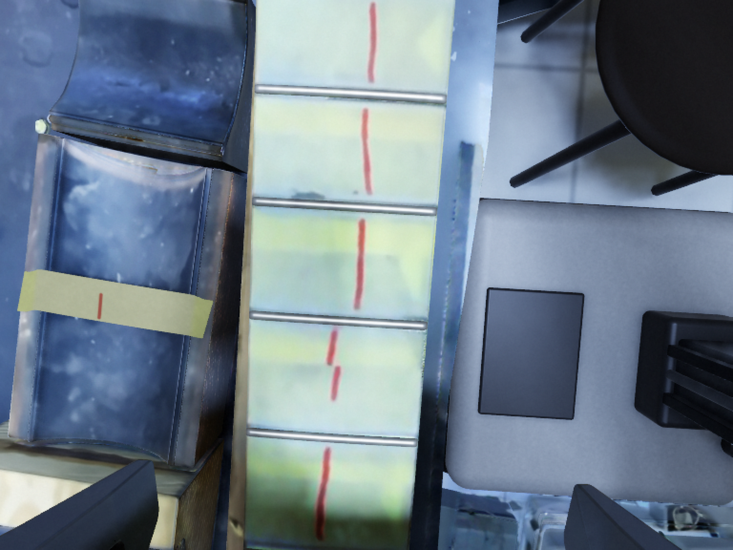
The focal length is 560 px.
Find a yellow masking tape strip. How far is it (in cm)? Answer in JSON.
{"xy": [85, 303], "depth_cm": 20.0}
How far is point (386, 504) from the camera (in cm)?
14.7
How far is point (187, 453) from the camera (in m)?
0.205
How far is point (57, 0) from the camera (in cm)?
23.3
